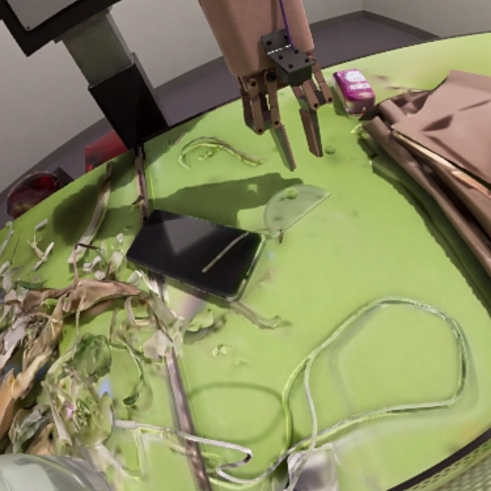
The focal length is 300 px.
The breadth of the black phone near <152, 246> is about 81 mm.
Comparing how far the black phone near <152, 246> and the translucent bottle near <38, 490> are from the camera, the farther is the black phone.
